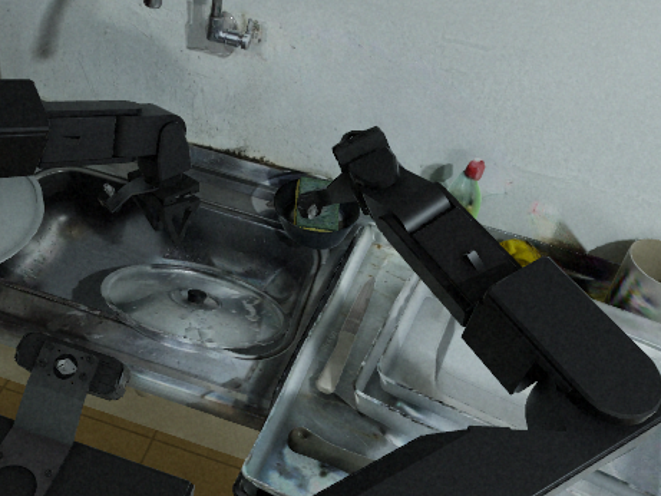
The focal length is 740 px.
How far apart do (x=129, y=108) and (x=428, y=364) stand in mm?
547

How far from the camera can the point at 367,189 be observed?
34.47 inches

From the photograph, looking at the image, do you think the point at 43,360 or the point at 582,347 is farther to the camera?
the point at 582,347

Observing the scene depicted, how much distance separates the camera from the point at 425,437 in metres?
0.669

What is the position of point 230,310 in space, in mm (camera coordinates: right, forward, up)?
(-164, 1202, -101)

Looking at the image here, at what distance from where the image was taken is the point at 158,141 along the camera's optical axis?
1.006 metres

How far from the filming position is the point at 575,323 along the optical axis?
710 mm

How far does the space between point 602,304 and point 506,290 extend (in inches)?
22.80

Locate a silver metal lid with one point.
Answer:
(177,311)

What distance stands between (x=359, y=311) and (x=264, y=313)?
188 mm

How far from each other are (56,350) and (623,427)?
1.598ft

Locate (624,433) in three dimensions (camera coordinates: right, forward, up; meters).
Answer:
(0.249, 0.675, -0.158)

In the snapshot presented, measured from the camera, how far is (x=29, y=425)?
59.4 cm

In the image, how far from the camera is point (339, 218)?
1312 mm

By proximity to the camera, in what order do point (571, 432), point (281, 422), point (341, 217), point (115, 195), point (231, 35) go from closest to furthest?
point (571, 432) < point (281, 422) < point (115, 195) < point (231, 35) < point (341, 217)

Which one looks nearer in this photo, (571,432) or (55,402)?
(55,402)

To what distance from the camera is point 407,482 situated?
0.627 meters

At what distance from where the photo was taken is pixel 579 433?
67.0cm
